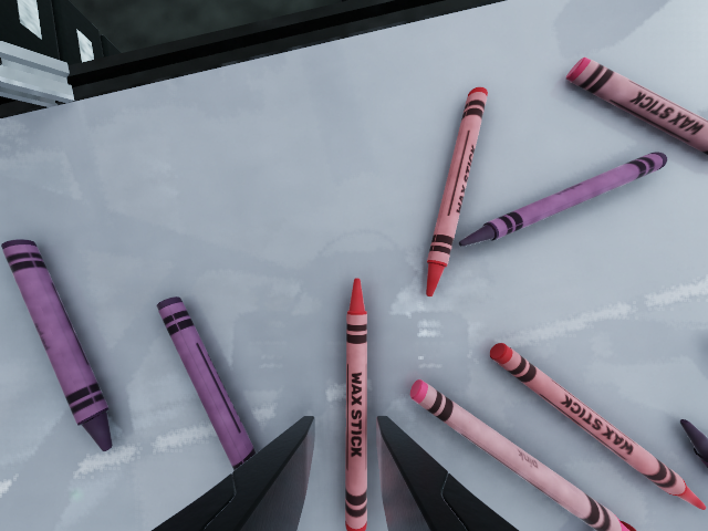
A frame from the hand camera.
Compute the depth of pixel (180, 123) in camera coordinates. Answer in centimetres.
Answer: 10.0
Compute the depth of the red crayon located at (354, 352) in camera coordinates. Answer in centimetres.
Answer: 8.3
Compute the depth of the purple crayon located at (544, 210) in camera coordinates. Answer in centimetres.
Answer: 8.8
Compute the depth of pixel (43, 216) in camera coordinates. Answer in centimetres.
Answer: 9.6
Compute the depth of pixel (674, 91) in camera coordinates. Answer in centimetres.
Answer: 10.0
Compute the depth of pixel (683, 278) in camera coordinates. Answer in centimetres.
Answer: 9.3
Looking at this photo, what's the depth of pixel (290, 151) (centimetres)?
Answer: 9.9
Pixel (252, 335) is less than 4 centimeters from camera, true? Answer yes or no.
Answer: No
